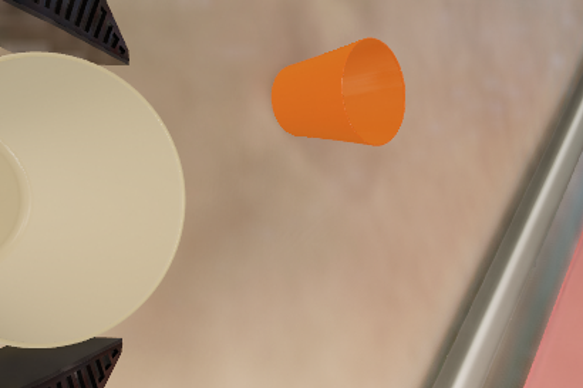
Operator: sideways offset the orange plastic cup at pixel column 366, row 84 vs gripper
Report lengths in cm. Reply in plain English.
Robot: To be in line with the orange plastic cup at pixel column 366, row 84, the fingertips should slide 6.9 cm to the right.
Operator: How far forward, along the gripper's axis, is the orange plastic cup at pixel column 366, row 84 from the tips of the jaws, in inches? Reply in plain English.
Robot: The forward offset of the orange plastic cup at pixel column 366, row 84 from the gripper's fingertips along the tool axis is 13.1 in.
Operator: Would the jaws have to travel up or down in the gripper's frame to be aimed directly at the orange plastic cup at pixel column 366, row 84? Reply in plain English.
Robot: In the end effector's frame, pointing straight at the orange plastic cup at pixel column 366, row 84 requires the gripper to move up.
